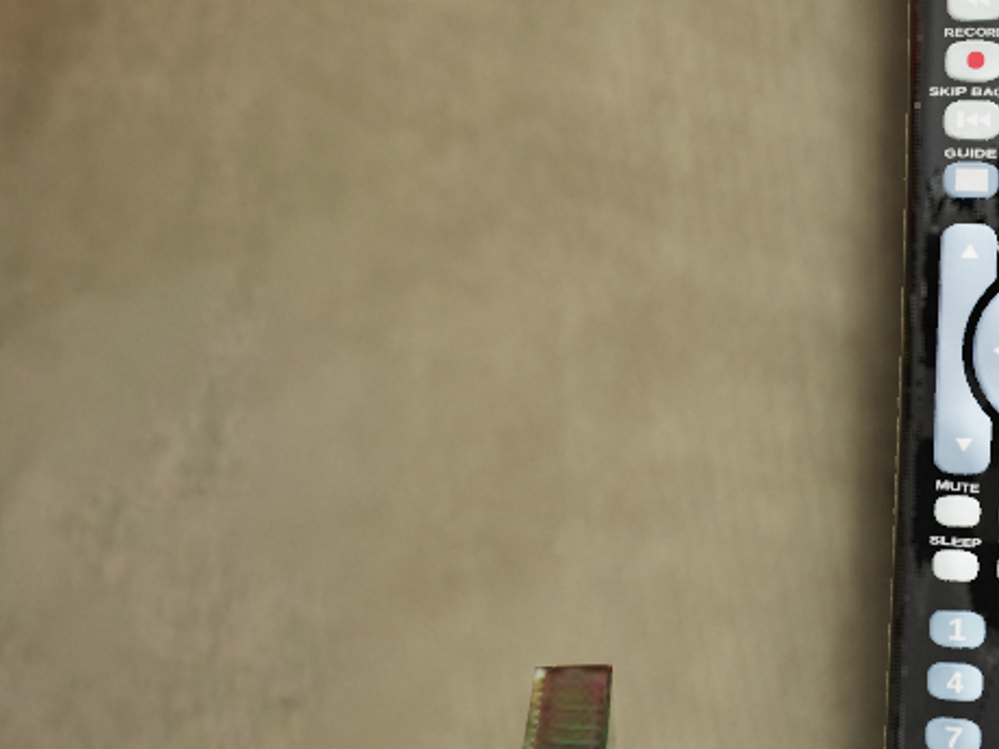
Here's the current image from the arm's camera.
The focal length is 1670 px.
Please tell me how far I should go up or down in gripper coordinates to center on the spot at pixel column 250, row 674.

down: 4.6 centimetres

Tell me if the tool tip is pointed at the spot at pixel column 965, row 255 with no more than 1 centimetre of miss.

no

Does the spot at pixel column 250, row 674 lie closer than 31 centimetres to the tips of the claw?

yes

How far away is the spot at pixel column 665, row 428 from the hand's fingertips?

about 12.2 centimetres

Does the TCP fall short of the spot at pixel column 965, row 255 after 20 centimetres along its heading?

no

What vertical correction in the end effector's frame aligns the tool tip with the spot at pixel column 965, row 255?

up: 2.7 centimetres

